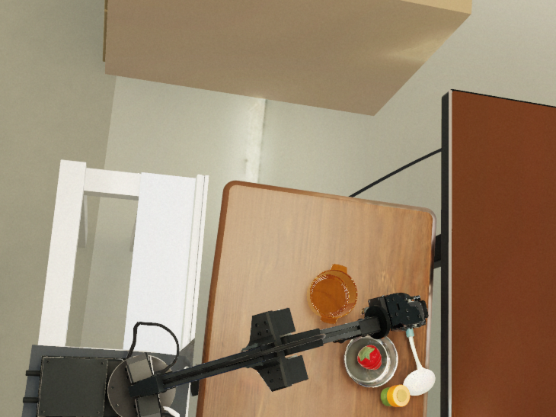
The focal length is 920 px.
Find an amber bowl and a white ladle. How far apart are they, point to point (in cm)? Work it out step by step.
Amber bowl: pixel (325, 290), depth ≈ 160.0 cm
White ladle: pixel (428, 375), depth ≈ 159.7 cm
Gap across the image ≈ 23.2 cm
Depth gap = 160.0 − 159.7 = 0.3 cm
Total distance = √(gap across the image² + depth gap²) = √(23.2² + 0.3²) = 23.2 cm
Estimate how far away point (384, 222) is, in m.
1.660
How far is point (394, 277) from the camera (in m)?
1.645
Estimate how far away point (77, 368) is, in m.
1.401
